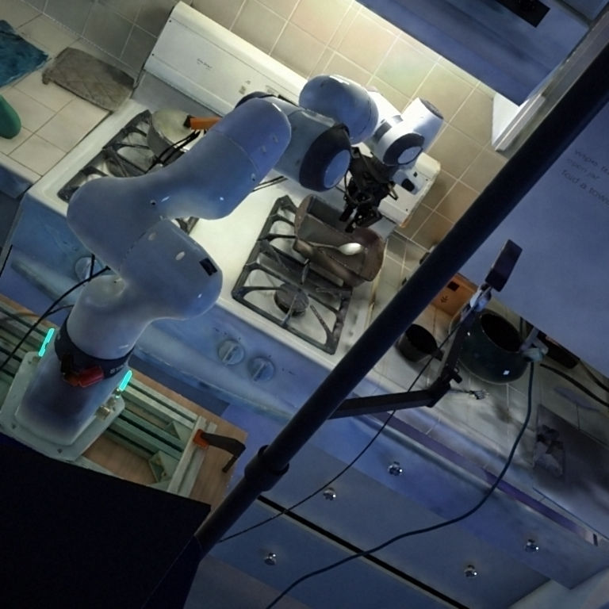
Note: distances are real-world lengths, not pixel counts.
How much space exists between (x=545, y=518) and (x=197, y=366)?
843mm

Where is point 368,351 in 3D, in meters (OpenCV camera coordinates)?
(0.069, 0.051, 0.850)

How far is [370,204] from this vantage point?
1785mm

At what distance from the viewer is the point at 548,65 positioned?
146.9 centimetres

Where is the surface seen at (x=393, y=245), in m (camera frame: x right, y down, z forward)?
(0.240, -0.159, 2.118)

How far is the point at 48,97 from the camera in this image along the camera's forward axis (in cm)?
179.8

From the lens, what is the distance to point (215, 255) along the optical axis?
172.2cm

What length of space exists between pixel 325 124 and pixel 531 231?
0.65 meters

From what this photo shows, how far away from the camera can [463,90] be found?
1.91m

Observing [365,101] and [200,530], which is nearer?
[200,530]

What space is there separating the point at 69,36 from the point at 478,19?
1095 millimetres

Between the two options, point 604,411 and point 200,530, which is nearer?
point 200,530

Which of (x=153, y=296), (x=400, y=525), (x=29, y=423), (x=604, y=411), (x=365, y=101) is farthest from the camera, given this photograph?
(x=604, y=411)

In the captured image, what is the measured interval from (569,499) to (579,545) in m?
0.12

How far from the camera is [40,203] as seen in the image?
5.098 feet

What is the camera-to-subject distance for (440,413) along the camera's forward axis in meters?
1.73

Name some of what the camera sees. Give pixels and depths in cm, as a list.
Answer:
- grey quilted pot holder [78, 63]: 193.5 cm
- dark green kettle [486, 344]: 184.8 cm
- dark cord [466, 515]: 174.8 cm
- burner grate [333, 342]: 167.9 cm

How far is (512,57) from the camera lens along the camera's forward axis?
56.57 inches
